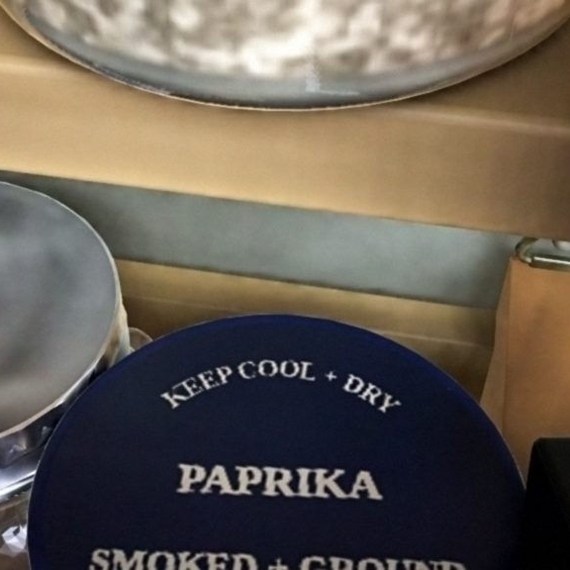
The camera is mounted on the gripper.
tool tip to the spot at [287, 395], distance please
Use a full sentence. The spot at [287, 395] lies roughly 0.6 in from the fingertips.
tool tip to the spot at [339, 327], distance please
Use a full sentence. The spot at [339, 327] lies roughly 1.0 in from the fingertips.
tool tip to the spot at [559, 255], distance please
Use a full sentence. The spot at [559, 255] lies roughly 2.7 in from the fingertips.
